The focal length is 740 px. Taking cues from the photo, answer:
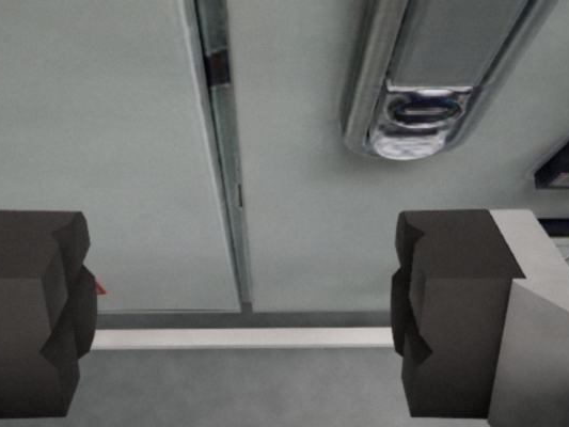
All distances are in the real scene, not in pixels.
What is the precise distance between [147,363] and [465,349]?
1284 mm

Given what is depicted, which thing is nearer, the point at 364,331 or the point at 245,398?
the point at 364,331

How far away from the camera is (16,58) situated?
0.145 m

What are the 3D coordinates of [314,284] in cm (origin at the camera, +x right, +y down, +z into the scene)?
(1.4, 3.4, 35.5)

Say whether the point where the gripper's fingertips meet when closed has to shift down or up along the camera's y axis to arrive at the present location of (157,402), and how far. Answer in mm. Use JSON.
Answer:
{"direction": "down", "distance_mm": 326}

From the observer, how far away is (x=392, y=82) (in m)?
0.141

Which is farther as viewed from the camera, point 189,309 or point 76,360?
point 189,309

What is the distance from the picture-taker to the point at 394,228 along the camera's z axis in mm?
264

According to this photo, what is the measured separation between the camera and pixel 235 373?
1.305 metres

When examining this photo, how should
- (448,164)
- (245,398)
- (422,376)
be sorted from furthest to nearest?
(245,398)
(448,164)
(422,376)

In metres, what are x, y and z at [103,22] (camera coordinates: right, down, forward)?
(-0.033, -0.034, 0.133)

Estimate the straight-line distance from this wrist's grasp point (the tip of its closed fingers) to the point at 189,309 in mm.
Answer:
331

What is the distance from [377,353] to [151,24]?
1235 millimetres

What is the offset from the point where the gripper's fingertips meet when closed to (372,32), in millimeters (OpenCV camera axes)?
(20, -36, 35)

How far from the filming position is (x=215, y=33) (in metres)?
0.146

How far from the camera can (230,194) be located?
9.50 inches

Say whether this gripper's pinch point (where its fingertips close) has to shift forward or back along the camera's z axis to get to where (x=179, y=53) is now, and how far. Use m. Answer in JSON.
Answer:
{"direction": "forward", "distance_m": 0.053}

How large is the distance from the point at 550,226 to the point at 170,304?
0.714ft

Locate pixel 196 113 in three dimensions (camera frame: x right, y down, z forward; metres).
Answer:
(-0.020, -0.023, 0.170)

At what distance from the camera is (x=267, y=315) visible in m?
1.336

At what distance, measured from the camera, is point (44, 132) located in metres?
0.179

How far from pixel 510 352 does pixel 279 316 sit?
1.276 m

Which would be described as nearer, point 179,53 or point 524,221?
point 524,221

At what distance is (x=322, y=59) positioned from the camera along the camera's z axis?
147 millimetres

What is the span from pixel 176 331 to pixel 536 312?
1046 millimetres

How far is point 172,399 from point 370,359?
1.173ft

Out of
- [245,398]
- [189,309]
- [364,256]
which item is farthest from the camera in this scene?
[245,398]
